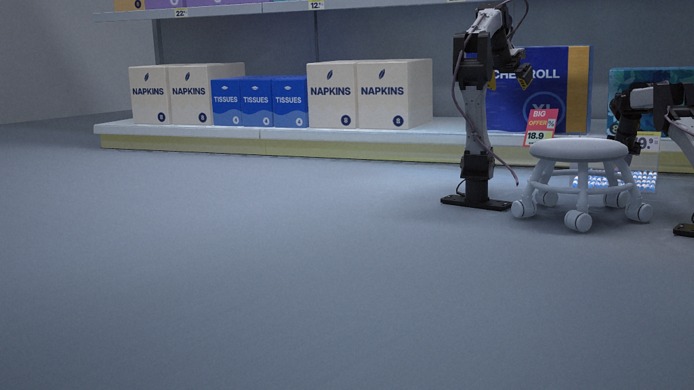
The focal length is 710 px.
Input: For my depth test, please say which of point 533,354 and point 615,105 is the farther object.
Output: Point 615,105.
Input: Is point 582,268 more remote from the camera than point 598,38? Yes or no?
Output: No.
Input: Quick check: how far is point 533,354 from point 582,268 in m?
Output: 0.43 m.
